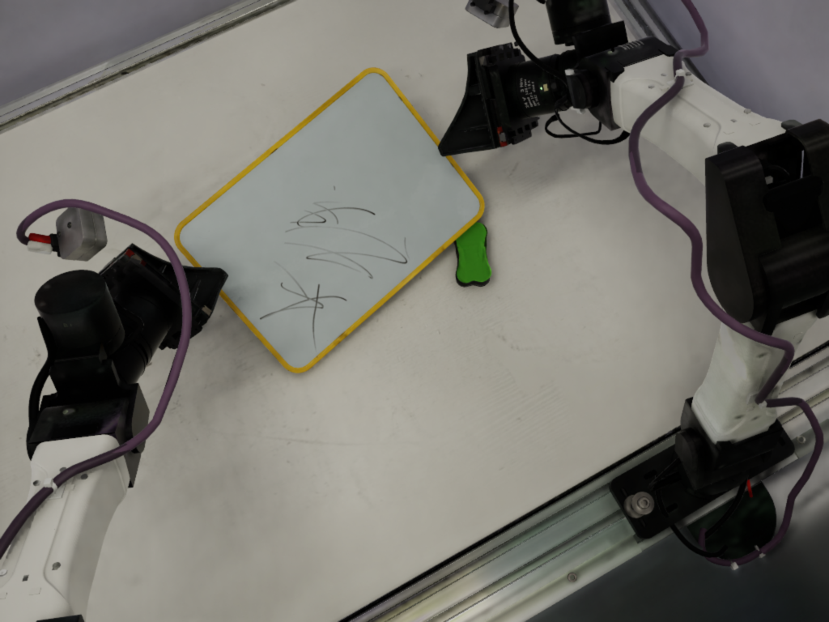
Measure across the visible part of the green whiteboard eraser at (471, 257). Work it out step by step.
Actual size ≈ 6.9 cm
Endpoints: (470, 226), (473, 284)
Size in pixels = √((473 - 470)² + (284 - 226)²) = 58 px
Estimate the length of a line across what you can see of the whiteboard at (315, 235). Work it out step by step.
Actual size ≈ 30.2 cm
Endpoints: (230, 307), (436, 136)
Size in pixels = √((436 - 230)² + (307 - 136)²) = 268 px
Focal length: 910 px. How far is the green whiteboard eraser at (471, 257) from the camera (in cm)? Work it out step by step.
Distance = focal length × actual size / size in pixels = 910 × 6.9 / 58 = 108.3 cm
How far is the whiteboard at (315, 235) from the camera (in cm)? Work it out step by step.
Distance = focal length × actual size / size in pixels = 910 × 30.2 / 268 = 102.5 cm
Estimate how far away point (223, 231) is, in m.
0.989
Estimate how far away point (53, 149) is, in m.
1.108
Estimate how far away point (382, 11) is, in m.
1.170
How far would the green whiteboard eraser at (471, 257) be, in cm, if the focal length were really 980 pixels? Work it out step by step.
Distance = focal length × actual size / size in pixels = 980 × 6.9 / 58 = 116.6 cm
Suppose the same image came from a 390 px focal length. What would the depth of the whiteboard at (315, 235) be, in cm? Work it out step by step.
Distance = focal length × actual size / size in pixels = 390 × 30.2 / 268 = 43.9 cm
